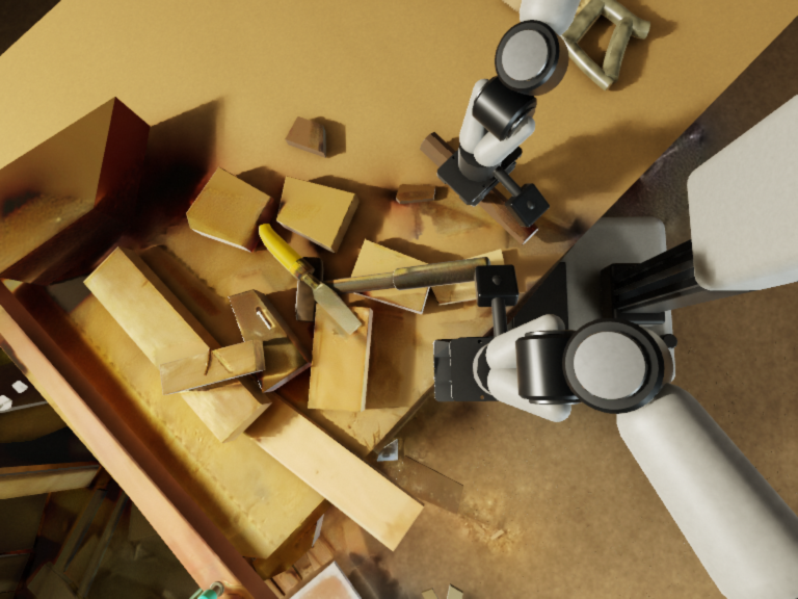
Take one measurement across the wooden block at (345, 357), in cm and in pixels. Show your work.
True size: about 8.1 cm
Endpoints: (312, 355), (368, 360)
Size in pixels = sqrt((368 - 312)^2 + (360 - 355)^2) = 56 px
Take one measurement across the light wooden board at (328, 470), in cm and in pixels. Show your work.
True size: about 7.6 cm
Endpoints: (315, 489), (348, 446)
Size in pixels = sqrt((348 - 315)^2 + (489 - 446)^2) = 54 px
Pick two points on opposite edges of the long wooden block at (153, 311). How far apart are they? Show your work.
True size: about 8.6 cm
Endpoints: (129, 334), (173, 294)
Size in pixels = sqrt((173 - 129)^2 + (334 - 294)^2) = 59 px
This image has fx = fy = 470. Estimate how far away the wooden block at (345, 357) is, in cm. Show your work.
Distance from the camera = focal length * true size / size in pixels = 470 * 8.1 / 56 = 68.0 cm
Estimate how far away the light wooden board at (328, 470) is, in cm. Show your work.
Distance from the camera = focal length * true size / size in pixels = 470 * 7.6 / 54 = 66.1 cm
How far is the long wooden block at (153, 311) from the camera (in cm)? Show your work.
Distance from the camera = focal length * true size / size in pixels = 470 * 8.6 / 59 = 68.5 cm
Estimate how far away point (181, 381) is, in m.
0.651
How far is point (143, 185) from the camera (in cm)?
78.8
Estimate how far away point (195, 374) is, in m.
0.651
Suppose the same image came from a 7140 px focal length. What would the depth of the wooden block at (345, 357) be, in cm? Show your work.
Distance from the camera = focal length * true size / size in pixels = 7140 * 8.1 / 56 = 1032.8 cm
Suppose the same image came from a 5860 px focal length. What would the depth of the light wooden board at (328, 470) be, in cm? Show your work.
Distance from the camera = focal length * true size / size in pixels = 5860 * 7.6 / 54 = 824.7 cm
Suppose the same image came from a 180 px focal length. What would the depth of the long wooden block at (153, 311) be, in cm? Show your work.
Distance from the camera = focal length * true size / size in pixels = 180 * 8.6 / 59 = 26.2 cm
